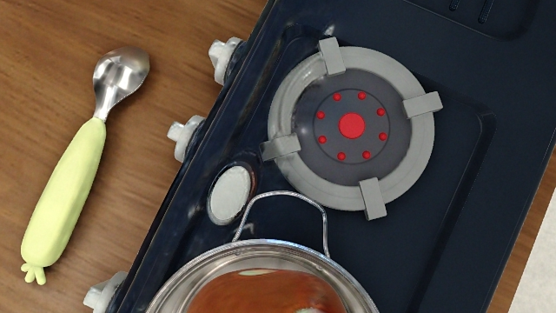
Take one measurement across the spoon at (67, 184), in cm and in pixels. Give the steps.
Real size ≈ 14.1 cm
Endpoints: (26, 272), (133, 46)
Size in pixels = √((133 - 26)² + (272 - 46)²) = 250 px
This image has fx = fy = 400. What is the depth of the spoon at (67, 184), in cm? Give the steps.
Distance from the camera = focal length × real size / size in pixels = 400 × 14.1 / 250 = 22.6 cm
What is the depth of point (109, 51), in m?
0.243
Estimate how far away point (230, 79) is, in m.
0.208
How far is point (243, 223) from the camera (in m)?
0.159
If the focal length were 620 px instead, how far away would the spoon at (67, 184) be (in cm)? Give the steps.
Distance from the camera = focal length × real size / size in pixels = 620 × 14.1 / 250 = 35.0 cm
